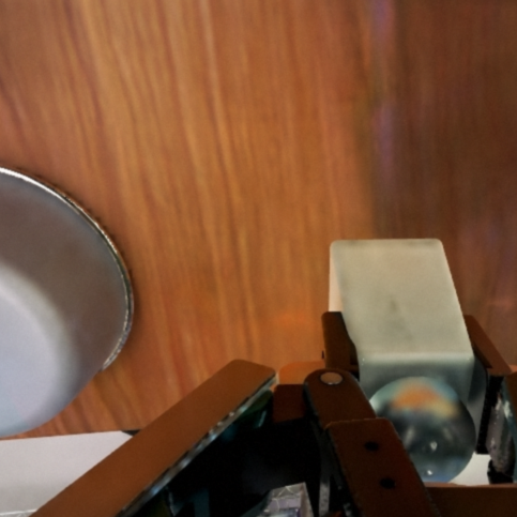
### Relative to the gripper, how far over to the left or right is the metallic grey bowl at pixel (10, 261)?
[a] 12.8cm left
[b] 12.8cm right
[a]

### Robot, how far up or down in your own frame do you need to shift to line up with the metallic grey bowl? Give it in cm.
1.0cm up

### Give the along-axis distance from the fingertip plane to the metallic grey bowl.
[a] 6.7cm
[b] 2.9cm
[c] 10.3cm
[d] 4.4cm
[d]

